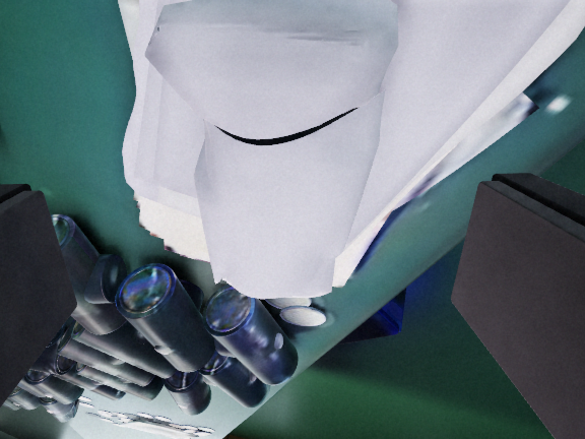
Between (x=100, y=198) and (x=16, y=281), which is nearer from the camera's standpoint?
(x=16, y=281)

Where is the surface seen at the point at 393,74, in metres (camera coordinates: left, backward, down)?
(-0.039, -0.140, -0.056)

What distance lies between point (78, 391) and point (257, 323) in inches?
18.76

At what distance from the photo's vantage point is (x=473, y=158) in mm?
178

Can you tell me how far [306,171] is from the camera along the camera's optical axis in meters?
0.10

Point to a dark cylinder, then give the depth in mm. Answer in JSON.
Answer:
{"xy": [147, 286], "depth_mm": 256}

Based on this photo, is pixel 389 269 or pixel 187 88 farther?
pixel 389 269

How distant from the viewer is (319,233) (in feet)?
0.42

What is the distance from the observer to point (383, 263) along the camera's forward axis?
250 mm

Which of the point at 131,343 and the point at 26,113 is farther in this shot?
the point at 131,343

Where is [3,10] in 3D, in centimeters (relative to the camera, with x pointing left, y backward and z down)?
(12.7, -14.4, -9.2)

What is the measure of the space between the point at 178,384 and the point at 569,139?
0.40 m

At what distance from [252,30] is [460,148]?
0.436ft

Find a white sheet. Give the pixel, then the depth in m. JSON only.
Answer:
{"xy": [143, 174], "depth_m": 0.198}

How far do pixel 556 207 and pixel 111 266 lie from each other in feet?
0.93

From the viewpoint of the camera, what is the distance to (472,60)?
13.4 centimetres

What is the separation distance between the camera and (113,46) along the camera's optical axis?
152 mm

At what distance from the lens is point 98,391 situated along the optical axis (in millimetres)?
483

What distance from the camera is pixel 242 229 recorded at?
12.7 centimetres
